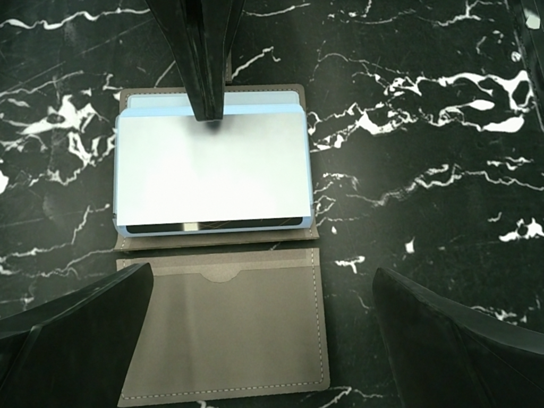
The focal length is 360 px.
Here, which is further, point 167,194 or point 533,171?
point 533,171

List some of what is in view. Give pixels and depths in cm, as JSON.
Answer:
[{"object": "black card", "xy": [181, 226], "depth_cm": 17.5}]

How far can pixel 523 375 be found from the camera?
6.7 centimetres

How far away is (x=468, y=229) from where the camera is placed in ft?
0.673

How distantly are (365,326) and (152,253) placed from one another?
0.119 meters

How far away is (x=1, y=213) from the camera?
0.190m

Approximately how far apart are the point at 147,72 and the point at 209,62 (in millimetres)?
81

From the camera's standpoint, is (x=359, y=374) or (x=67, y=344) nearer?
(x=67, y=344)

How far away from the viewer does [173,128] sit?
0.184m

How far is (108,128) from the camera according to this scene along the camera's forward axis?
203mm

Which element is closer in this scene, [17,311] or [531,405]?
[531,405]

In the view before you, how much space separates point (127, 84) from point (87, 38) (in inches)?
1.50

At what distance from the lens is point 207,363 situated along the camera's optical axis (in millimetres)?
179

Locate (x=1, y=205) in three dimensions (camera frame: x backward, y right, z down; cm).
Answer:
(-19.1, -14.2, 0.1)

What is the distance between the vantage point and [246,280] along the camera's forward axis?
188 mm

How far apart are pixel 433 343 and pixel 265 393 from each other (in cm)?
10.8

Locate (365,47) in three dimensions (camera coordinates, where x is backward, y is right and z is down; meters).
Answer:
(-0.224, 0.058, -0.097)

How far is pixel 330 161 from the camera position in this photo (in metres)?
0.208
